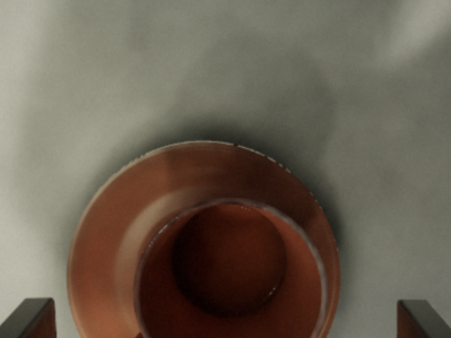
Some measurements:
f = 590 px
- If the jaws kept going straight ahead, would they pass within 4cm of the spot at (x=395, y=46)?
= No
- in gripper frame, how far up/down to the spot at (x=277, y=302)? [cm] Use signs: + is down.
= 1.6
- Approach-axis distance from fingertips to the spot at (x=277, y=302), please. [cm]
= 4.9
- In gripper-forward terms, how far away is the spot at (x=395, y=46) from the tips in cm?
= 7.1
